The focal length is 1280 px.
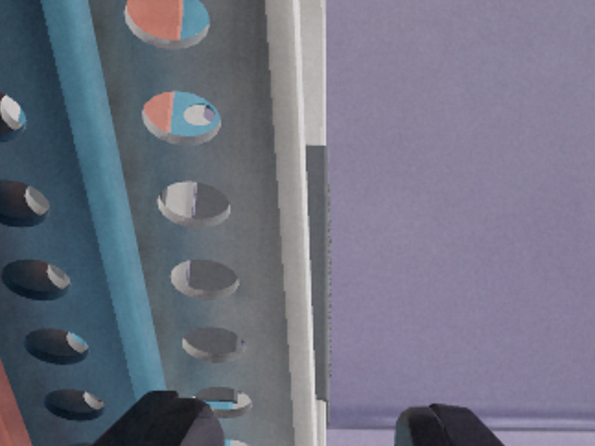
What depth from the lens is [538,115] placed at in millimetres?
649

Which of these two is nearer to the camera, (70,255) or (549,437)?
(70,255)

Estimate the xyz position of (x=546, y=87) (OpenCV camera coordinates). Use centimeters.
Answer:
(12.5, -6.8, 63.7)

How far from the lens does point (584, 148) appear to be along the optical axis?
66.3cm

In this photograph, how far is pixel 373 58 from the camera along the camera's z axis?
628 millimetres

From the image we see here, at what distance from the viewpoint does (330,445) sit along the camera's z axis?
83.1cm

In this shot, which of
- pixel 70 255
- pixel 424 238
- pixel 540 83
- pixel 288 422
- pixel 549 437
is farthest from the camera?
pixel 549 437

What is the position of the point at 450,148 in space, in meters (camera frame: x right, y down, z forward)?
(0.080, -0.039, 0.666)

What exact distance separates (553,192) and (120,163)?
562 mm

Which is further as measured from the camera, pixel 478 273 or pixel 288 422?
pixel 478 273

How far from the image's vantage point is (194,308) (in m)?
0.17

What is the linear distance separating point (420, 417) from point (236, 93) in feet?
0.13

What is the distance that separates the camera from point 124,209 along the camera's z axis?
0.491ft

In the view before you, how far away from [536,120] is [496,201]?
5.9 centimetres

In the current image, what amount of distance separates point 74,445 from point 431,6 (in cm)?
43.7

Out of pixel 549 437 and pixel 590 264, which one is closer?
pixel 590 264

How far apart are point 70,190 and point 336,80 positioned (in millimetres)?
494

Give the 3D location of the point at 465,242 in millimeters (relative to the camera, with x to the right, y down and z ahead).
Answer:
(94, 11, 714)

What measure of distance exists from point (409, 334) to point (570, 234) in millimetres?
121

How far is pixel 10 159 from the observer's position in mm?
147

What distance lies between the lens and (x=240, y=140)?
14.7cm

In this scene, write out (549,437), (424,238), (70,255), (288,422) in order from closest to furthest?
(70,255) < (288,422) < (424,238) < (549,437)

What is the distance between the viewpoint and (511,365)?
788 millimetres
